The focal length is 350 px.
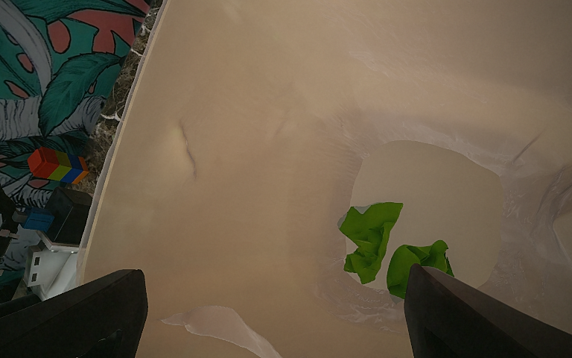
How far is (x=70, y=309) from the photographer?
61 mm

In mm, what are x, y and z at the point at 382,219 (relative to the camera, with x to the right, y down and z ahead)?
(92, 39, 335)

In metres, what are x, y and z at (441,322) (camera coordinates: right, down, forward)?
(0.031, 0.028, 0.069)

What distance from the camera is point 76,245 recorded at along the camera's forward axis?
9.83 inches

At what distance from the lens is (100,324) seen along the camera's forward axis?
69 millimetres

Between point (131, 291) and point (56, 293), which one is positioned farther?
point (56, 293)

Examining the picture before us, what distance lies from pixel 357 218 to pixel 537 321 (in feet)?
0.990

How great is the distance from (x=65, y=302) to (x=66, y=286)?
22.7 centimetres

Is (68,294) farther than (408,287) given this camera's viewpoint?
No

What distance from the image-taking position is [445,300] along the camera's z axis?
6.7 cm

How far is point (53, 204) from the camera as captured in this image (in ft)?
0.803

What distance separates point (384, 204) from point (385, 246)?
48mm

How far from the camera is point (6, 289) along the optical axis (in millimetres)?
618

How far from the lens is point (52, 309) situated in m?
0.060

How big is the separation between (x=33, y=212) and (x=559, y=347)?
26.9 centimetres

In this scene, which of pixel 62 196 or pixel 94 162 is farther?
pixel 94 162

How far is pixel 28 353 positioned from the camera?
0.050 meters
